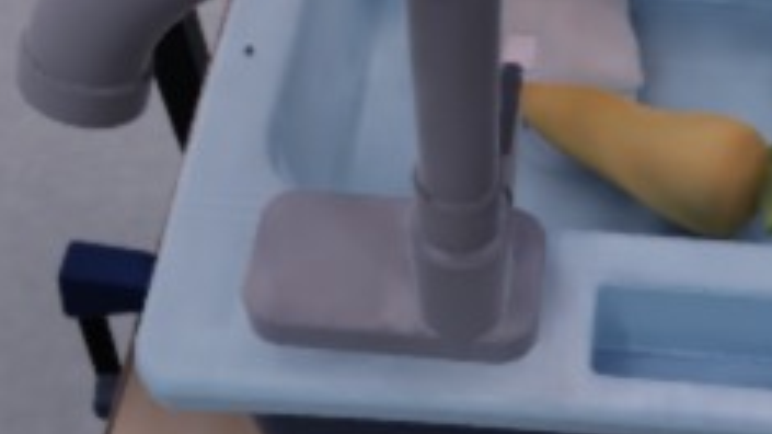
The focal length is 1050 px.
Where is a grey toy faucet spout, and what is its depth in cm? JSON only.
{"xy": [119, 24], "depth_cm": 16.5}
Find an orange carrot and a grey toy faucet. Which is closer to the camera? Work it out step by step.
Orange carrot: at (721, 172), depth ≈ 36.4 cm
Grey toy faucet: at (336, 294), depth ≈ 29.8 cm
Comparison: 29.8 < 36.4
Closer: grey toy faucet
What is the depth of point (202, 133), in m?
0.343
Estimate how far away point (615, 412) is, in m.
0.298
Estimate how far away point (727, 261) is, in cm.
32.7
